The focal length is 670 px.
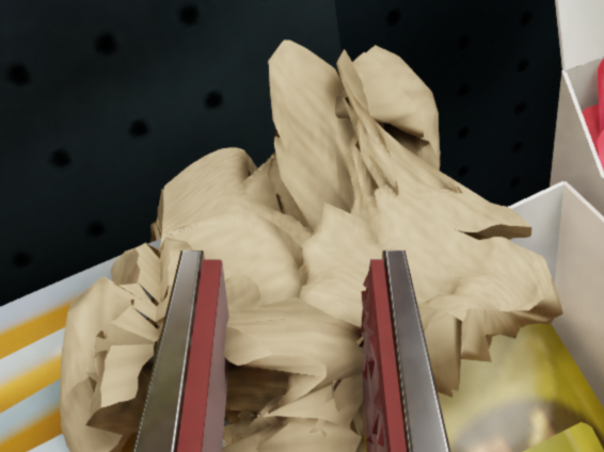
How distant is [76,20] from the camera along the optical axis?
0.18m

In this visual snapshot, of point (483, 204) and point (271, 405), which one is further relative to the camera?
point (483, 204)

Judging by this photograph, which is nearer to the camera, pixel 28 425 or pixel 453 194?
pixel 28 425

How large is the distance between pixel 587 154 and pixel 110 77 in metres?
0.13

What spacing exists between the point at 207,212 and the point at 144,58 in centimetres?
6.2

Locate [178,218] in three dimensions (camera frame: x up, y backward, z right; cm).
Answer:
(0.2, -16.4, -3.0)

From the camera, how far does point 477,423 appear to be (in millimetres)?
192

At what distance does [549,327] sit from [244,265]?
4.38 inches

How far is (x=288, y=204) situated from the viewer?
6.55 inches

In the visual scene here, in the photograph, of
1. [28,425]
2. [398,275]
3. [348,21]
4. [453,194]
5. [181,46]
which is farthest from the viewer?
[348,21]

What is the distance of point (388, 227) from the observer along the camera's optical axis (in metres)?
0.15

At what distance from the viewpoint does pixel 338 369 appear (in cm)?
10.8

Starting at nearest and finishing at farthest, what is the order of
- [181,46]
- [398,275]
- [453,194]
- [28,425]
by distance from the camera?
[398,275]
[28,425]
[453,194]
[181,46]

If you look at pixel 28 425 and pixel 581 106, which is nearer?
pixel 28 425

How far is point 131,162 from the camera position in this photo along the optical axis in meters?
0.21

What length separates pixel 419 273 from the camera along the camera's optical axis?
5.66 inches

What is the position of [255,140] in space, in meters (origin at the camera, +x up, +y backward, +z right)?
(0.029, -0.226, -0.016)

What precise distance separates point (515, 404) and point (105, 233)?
13.9 cm

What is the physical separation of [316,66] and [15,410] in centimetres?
10.3

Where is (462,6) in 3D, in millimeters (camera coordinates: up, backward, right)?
(82, -249, 60)

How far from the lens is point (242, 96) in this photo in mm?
214

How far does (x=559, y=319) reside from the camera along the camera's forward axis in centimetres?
20.8
